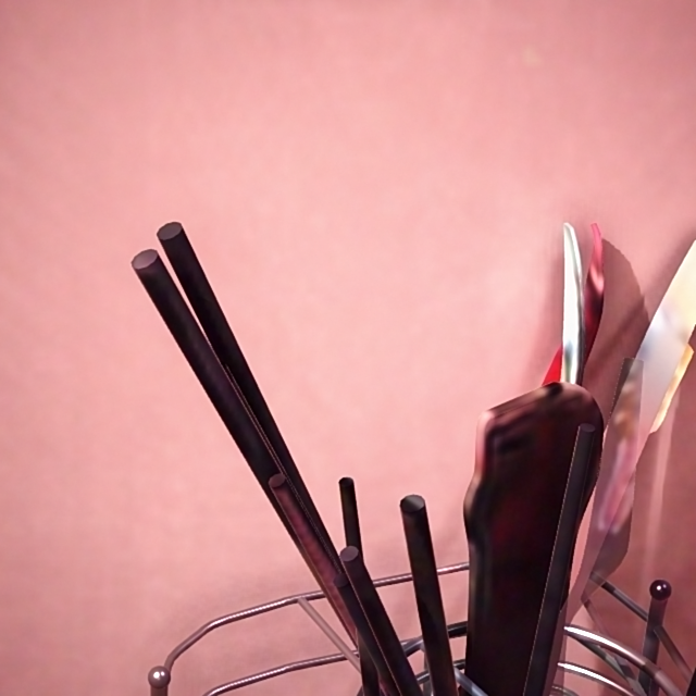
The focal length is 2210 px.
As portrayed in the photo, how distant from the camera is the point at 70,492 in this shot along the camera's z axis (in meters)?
0.571

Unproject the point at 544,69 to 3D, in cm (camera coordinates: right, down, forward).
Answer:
(4.8, -6.8, 54.3)

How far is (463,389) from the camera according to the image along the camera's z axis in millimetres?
591

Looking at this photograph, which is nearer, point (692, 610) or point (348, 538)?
point (348, 538)

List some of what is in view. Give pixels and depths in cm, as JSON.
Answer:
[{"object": "wire pen basket", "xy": [592, 639], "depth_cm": 55.1}, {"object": "dark reddish-brown rod", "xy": [281, 482], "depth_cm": 46.2}, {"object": "black stick", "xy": [417, 538], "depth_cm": 44.2}]

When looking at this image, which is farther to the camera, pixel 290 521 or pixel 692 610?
pixel 692 610

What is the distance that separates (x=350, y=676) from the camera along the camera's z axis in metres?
0.638

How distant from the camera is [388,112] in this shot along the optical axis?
0.536 metres

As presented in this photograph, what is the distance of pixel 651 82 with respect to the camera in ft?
1.818

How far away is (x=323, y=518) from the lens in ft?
1.974

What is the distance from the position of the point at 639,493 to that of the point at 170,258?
225mm

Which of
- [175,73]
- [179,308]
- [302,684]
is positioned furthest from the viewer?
[302,684]

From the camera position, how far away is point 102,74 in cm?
50.8

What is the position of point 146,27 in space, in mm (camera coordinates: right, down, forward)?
(-46, -73, 505)

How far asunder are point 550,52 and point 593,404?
0.088 m

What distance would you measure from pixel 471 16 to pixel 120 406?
13.2cm

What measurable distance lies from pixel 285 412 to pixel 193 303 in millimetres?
124

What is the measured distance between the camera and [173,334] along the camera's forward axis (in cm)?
44.6
